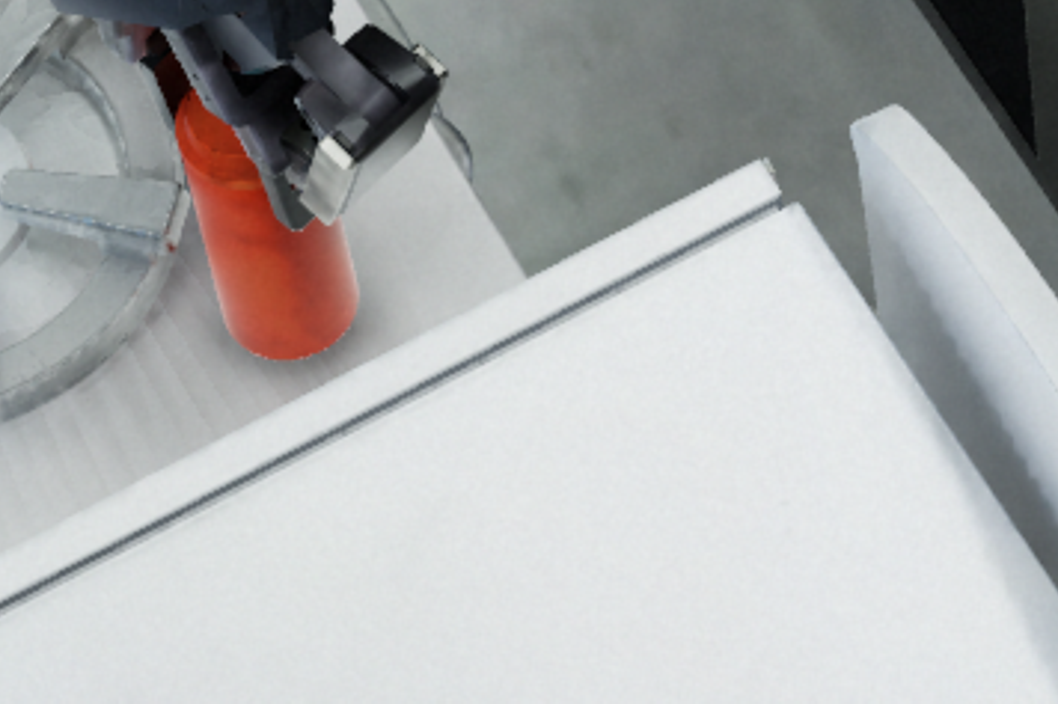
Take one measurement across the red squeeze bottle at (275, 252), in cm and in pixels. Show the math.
Physical size: about 3.5 cm
Edges: (211, 269), (344, 235)
Size in pixels = sqrt((344 - 211)^2 + (269 - 235)^2) = 137 px
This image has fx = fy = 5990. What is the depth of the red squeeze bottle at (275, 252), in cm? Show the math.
Distance = focal length * physical size / size in pixels = 5990 * 3.5 / 137 = 153.0 cm
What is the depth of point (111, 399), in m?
1.52
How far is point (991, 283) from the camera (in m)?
1.02
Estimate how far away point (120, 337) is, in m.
1.52
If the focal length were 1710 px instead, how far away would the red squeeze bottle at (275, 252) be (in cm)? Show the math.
Distance = focal length * physical size / size in pixels = 1710 * 3.5 / 137 = 43.7 cm
